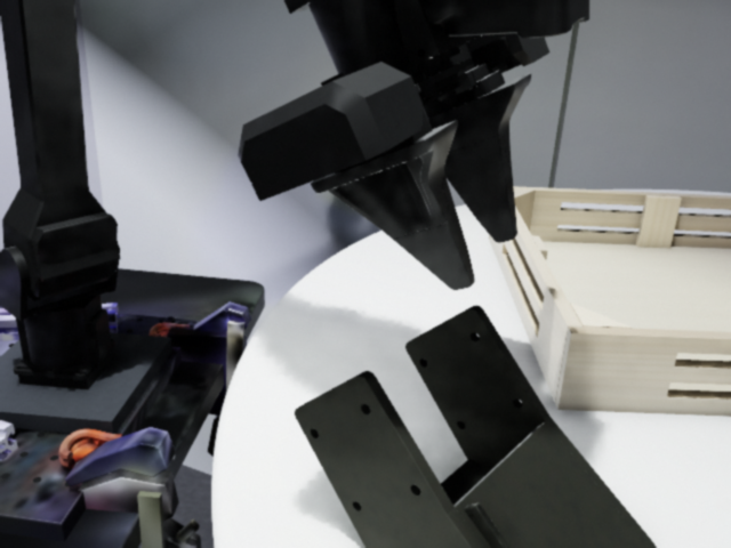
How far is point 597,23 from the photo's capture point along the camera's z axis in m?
1.158

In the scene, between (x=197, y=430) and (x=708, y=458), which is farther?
(x=197, y=430)

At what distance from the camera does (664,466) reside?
379 millimetres

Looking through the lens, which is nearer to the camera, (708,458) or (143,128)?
(708,458)

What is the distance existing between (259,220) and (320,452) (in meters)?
1.299

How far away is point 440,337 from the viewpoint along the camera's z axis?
36.1cm

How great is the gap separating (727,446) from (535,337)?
133 mm

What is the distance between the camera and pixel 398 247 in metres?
0.651

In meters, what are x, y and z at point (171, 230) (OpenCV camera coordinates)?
(-0.459, -0.104, 1.699)

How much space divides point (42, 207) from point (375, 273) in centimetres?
26.0

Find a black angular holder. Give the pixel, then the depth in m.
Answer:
[519,475], 0.306 m

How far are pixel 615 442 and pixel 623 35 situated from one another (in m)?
0.932

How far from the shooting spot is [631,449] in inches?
15.40

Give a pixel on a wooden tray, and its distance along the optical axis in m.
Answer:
(584, 339), 0.404 m

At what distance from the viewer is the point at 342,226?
1.498 m

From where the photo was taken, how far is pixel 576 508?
1.021 feet

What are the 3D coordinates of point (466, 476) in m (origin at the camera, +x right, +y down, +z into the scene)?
(0.051, 0.102, 0.360)

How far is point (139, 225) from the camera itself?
5.699ft

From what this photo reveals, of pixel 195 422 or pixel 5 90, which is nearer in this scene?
pixel 195 422
